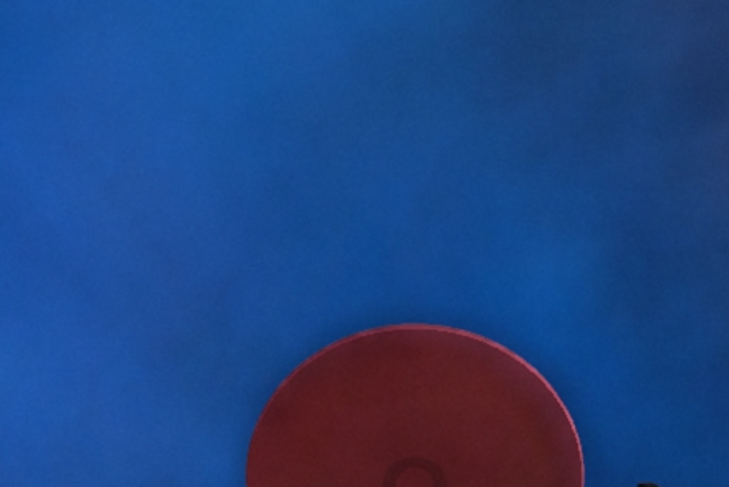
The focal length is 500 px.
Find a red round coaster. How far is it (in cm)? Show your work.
Pixel: (354, 448)
Edge pixels: (246, 475), (583, 475)
Size in pixels = 583 - 246 = 337 px
Actual size ≈ 8.8 cm
Depth = focal length × actual size / size in pixels = 500 × 8.8 / 337 = 13.1 cm
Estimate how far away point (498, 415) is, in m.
0.127
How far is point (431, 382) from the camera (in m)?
0.125
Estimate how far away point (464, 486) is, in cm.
13.2
